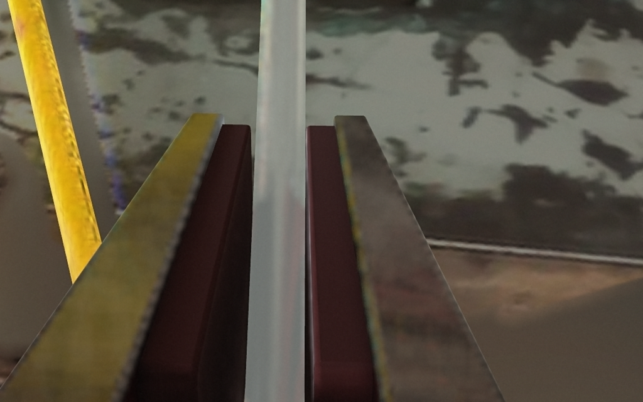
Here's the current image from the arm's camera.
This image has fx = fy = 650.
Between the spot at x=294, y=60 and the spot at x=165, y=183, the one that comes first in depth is the spot at x=165, y=183.
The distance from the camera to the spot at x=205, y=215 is 0.049 meters.
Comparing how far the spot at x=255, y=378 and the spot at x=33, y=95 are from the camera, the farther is the spot at x=33, y=95.
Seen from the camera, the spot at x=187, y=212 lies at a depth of 0.049 meters.
